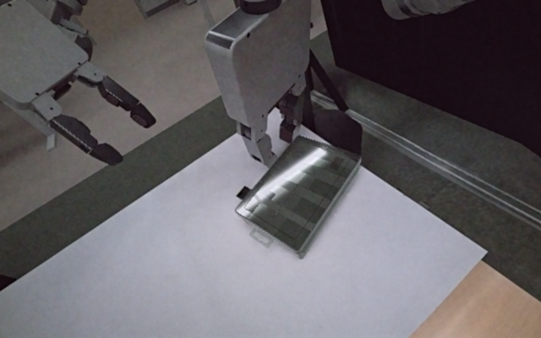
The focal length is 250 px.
**Which is farther away in this picture, the grey green compartment box at (312, 165) or the surface at (205, 172)?**
The surface at (205, 172)

**Camera-to-surface at (262, 116) range (cm)? A rough figure will do.**
Approximately 35 cm

**What distance separates the surface at (193, 183) from the camera (cm)? A rough figure will do.**
Approximately 55 cm

**Of the two, the surface at (435, 48) and the surface at (175, 329), which is closest to the camera?**
The surface at (175, 329)

